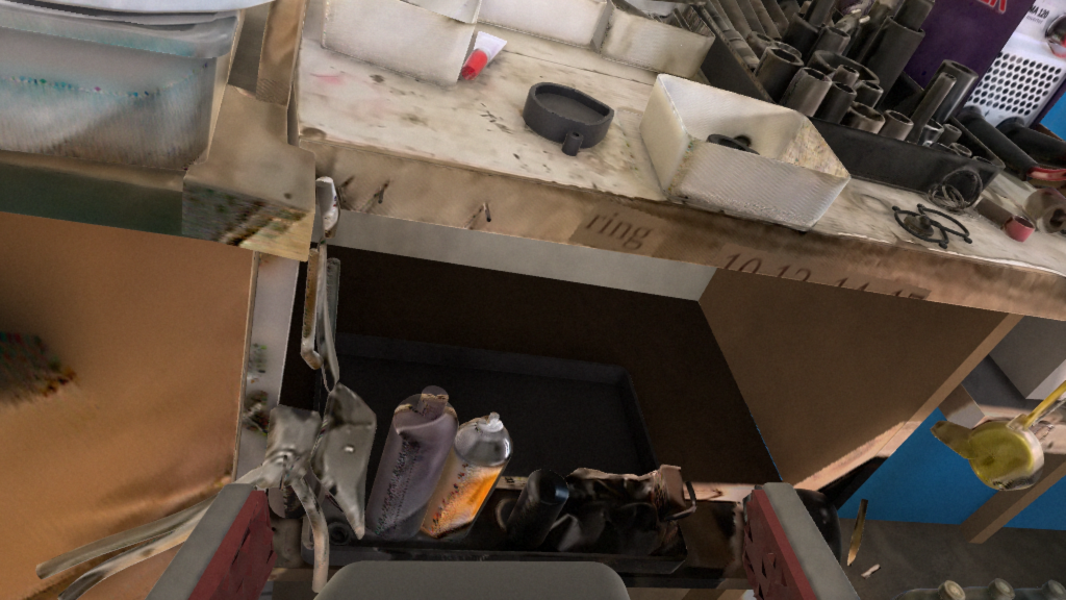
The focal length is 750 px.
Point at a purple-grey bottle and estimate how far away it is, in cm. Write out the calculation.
Location: (435, 425)
Edges: (382, 454), (442, 472)
Apparent span = sqrt((442 - 382)**2 + (472 - 454)**2) = 63 px
Actual span ~ 5.3 cm
Distance = focal length * actual span / apparent span = 750 * 5.3 / 63 = 63.1 cm
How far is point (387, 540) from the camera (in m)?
0.675
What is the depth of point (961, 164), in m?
0.569
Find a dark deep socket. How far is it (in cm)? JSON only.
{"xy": [783, 64], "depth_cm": 54.0}
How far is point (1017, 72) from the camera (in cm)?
65.2
